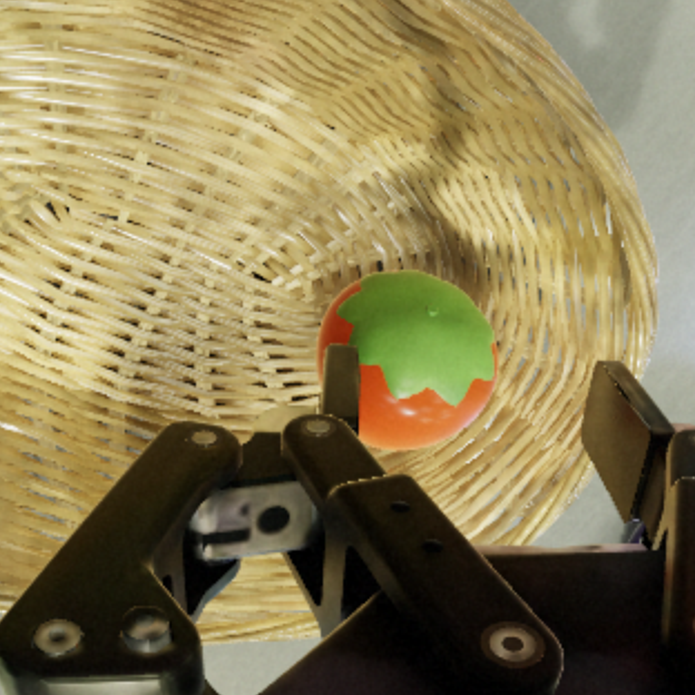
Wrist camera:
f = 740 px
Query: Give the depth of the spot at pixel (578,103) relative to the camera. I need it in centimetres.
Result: about 13.1 centimeters
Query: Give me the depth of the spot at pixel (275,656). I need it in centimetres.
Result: about 27.3 centimeters
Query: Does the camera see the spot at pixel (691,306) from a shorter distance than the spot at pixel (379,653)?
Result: no
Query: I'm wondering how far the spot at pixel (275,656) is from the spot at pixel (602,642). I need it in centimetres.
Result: about 21.8 centimeters
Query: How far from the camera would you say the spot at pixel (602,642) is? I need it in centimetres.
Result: about 8.1 centimeters
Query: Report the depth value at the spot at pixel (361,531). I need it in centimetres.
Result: about 9.2 centimeters
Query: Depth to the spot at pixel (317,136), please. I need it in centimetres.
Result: about 17.5 centimeters
